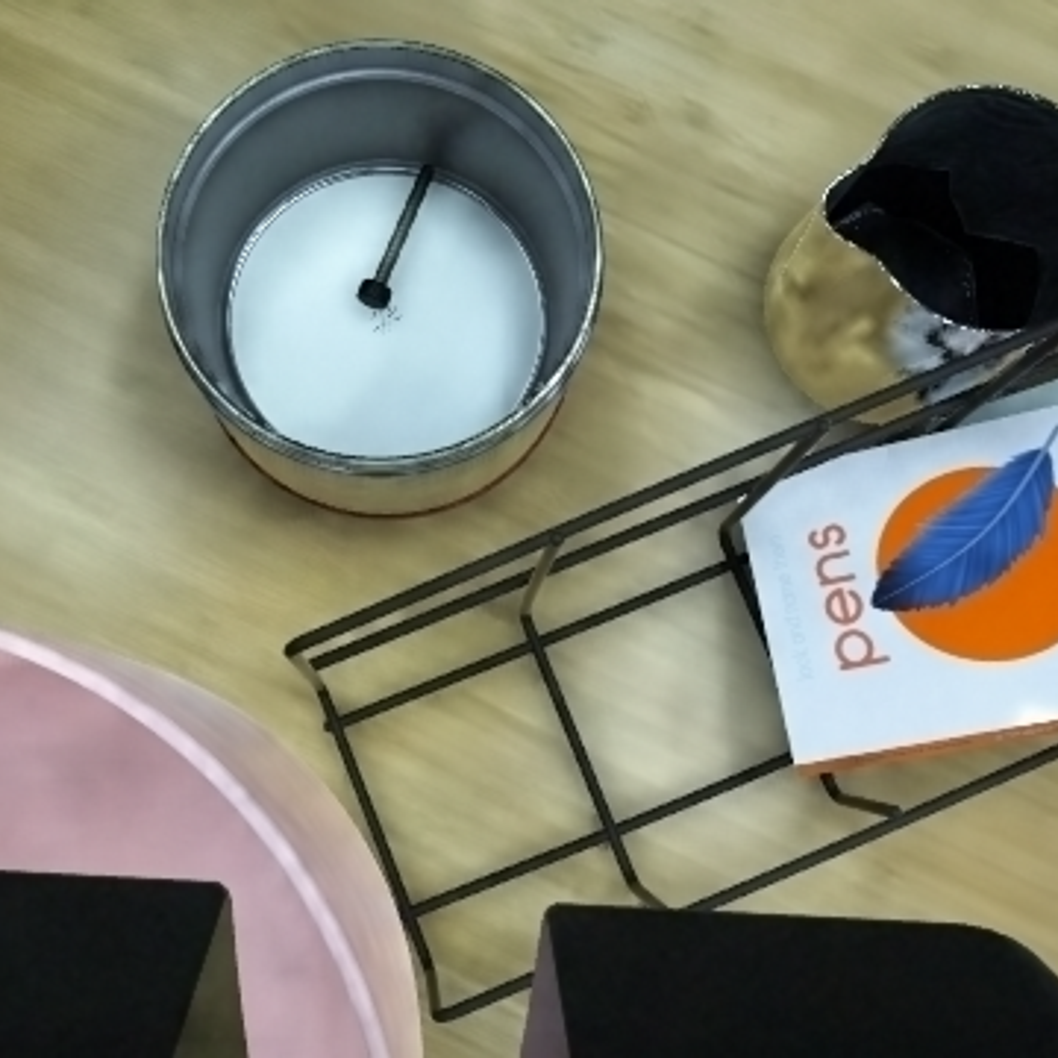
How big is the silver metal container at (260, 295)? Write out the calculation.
Real size: about 12.4 cm
Opposite edges: (270, 481), (480, 61)
Size in pixels = sqrt((480 - 270)^2 + (481 - 61)^2) = 470 px
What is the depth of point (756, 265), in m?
0.42
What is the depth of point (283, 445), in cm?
32.3
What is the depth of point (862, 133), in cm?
43.0
